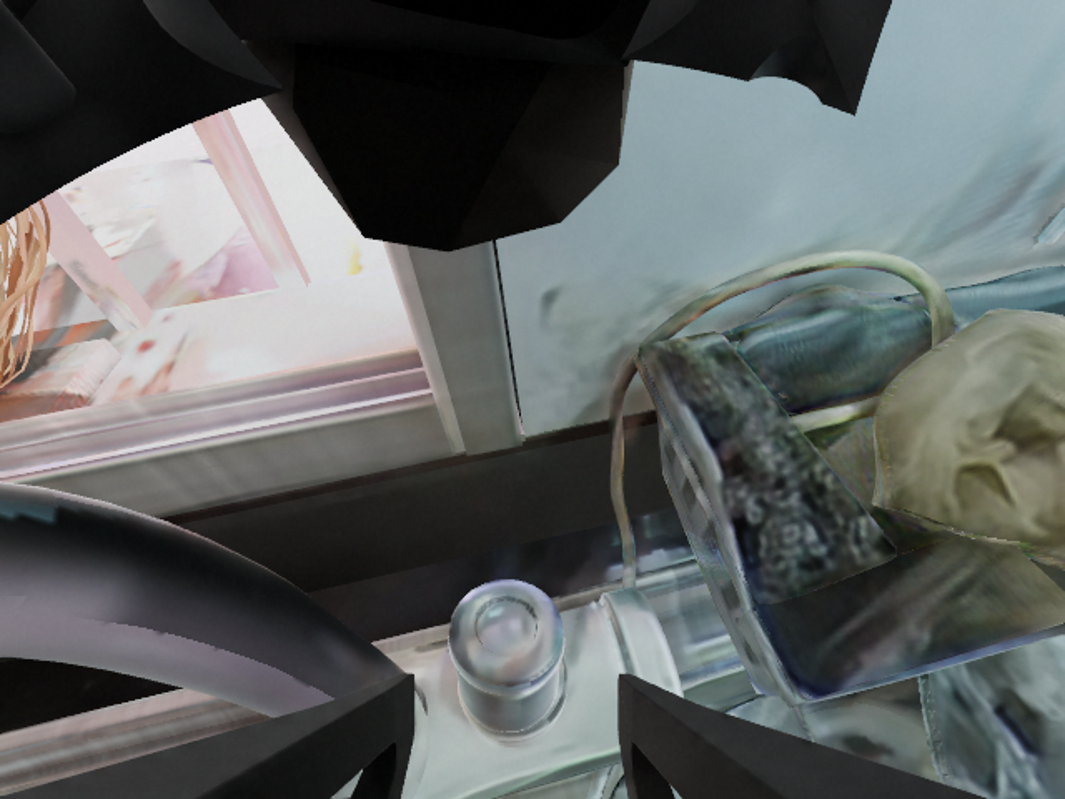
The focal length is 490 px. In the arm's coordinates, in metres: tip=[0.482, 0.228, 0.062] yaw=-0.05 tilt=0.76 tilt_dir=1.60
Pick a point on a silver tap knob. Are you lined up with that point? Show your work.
Silver tap knob: pixel (523, 678)
Where the gripper would land, going straight down: (543, 765)
Gap right in the image ~ -0.001 m
Gap up in the image ~ 0.012 m
Image right, in the arm's axes = (cos(yaw), sin(yaw)) = (cos(-0.05), sin(-0.05)) = (0.999, -0.050)
Image up, in the arm's axes = (-sin(yaw), cos(yaw)) = (0.050, 0.999)
Move = gap right * image right + gap up * image up = -0.001 * (0.999, -0.050) + 0.012 * (0.050, 0.999) = (0.000, 0.012) m
Goal = tip + move = (0.482, 0.228) + (0.000, 0.012) = (0.482, 0.240) m
Length of the move = sqrt(0.000**2 + 0.012**2) = 0.012 m
Lined up (within 0.02 m)? 0.012 < 0.02, so yes
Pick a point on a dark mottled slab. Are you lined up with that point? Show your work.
Dark mottled slab: pixel (772, 476)
Where the gripper would land, going straight down: (543, 765)
Gap right in the image ~ 0.088 m
Gap up in the image ~ 0.076 m
Image right, in the arm's axes = (cos(yaw), sin(yaw)) = (cos(-0.05), sin(-0.05)) = (0.999, -0.050)
Image up, in the arm's axes = (-sin(yaw), cos(yaw)) = (0.050, 0.999)
Move = gap right * image right + gap up * image up = 0.088 * (0.999, -0.050) + 0.076 * (0.050, 0.999) = (0.092, 0.072) m
Goal = tip + move = (0.482, 0.228) + (0.092, 0.072) = (0.574, 0.300) m
Length of the move = sqrt(0.092**2 + 0.072**2) = 0.117 m
Lined up (within 0.02 m)? 0.117 >= 0.02, so no
